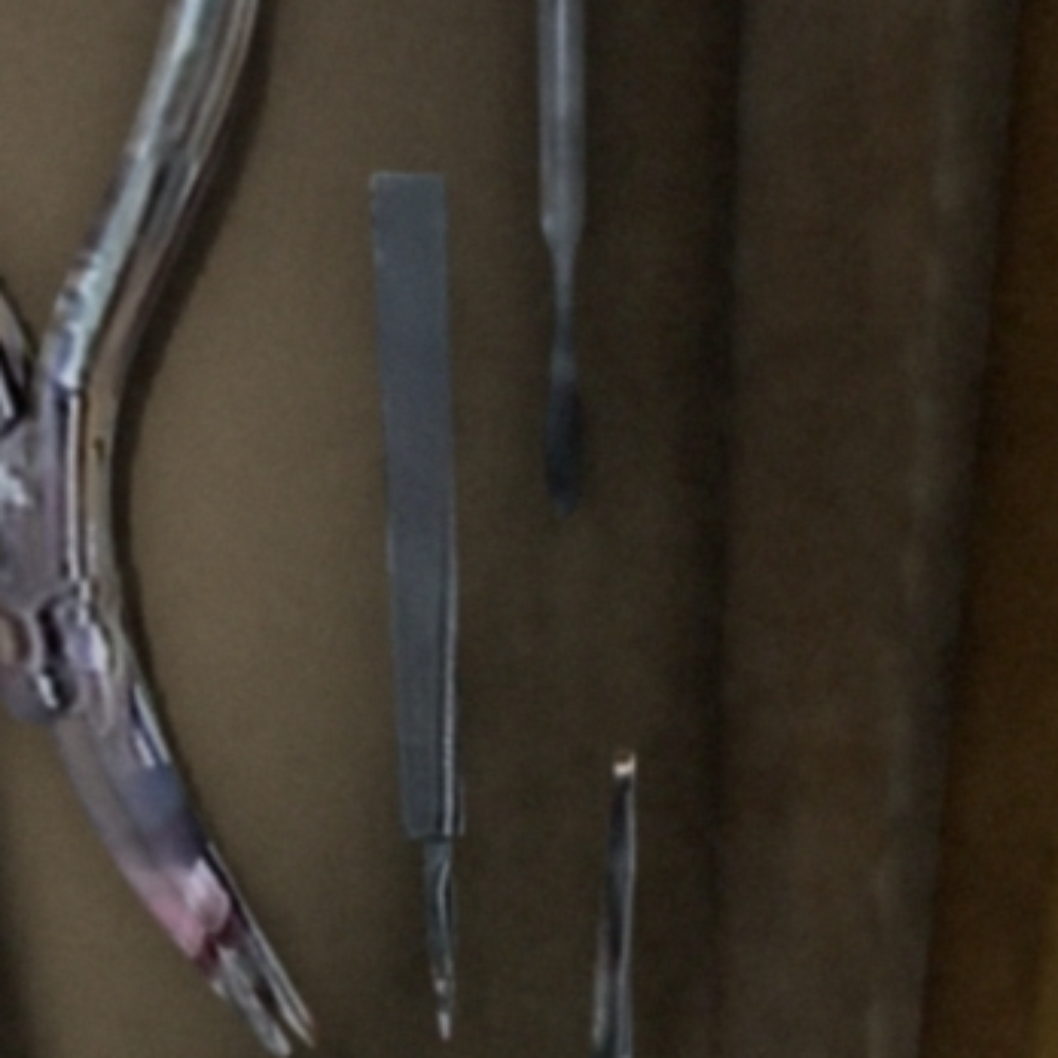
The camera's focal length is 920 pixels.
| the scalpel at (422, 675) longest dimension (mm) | 117 |
